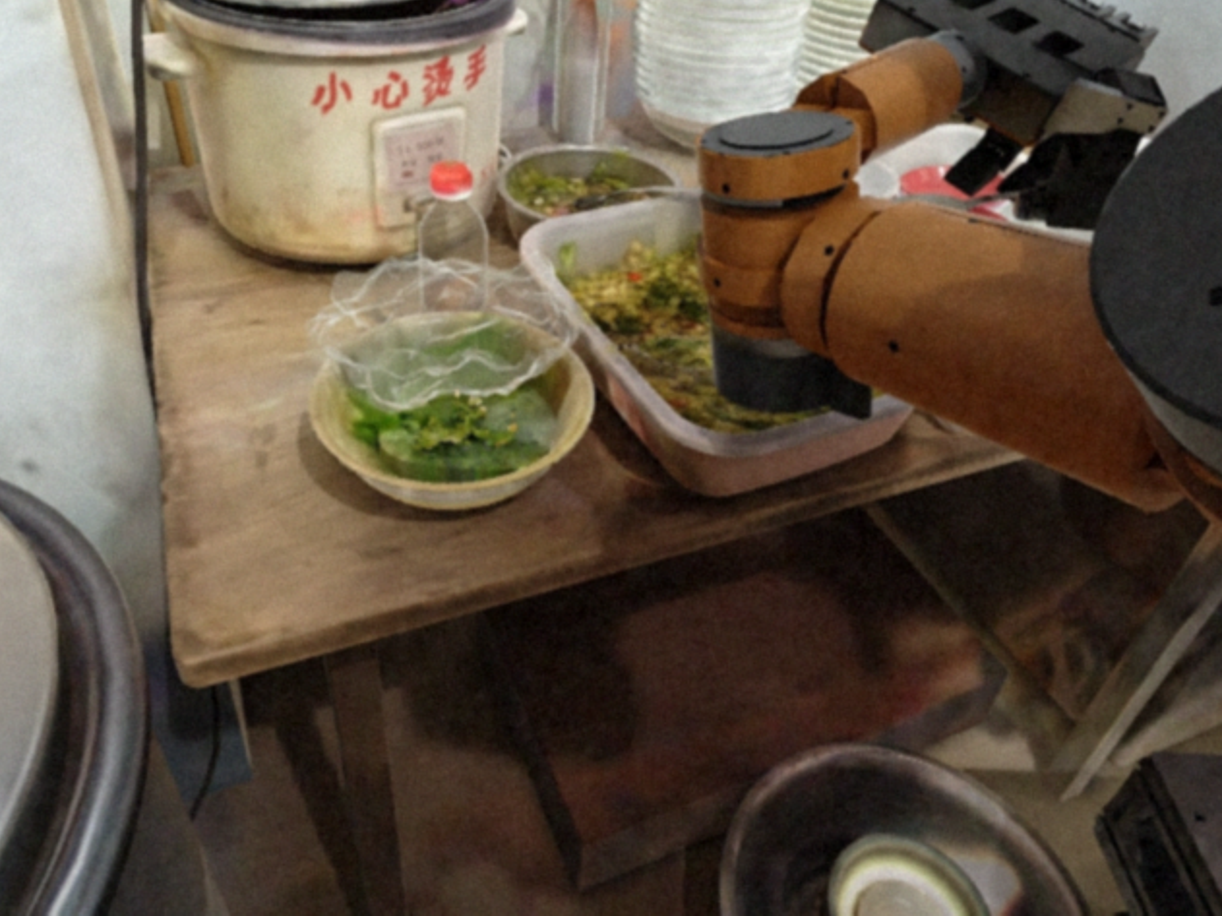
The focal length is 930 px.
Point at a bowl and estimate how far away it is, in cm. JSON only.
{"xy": [851, 882], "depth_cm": 102.4}
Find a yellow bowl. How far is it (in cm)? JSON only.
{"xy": [341, 428], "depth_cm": 57.6}
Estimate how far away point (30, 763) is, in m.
0.426
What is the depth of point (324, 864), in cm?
110.6
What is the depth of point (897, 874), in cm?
103.7
